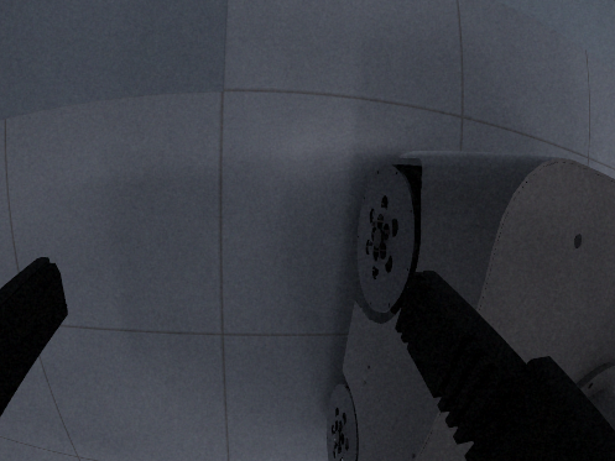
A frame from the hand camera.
What's the distance to pixel (x=261, y=357) from the camera position, in meters? Digits only.

0.565

Estimate the camera's range to pixel (x=370, y=36). (Unit: meters) Digits only.

0.481

What's the distance to pixel (x=389, y=326) from the camera position, in meters? Digits only.

0.366

